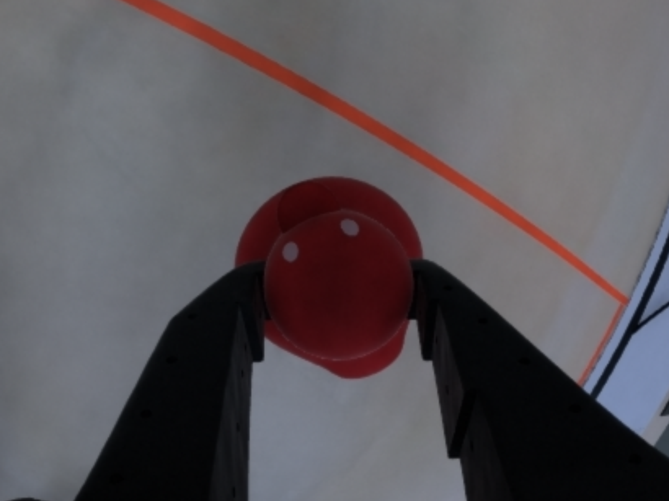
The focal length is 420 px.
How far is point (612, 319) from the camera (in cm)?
24.5
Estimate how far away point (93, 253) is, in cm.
12.7
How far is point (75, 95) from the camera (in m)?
0.114
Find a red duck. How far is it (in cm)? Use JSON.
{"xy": [320, 268], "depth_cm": 6.2}
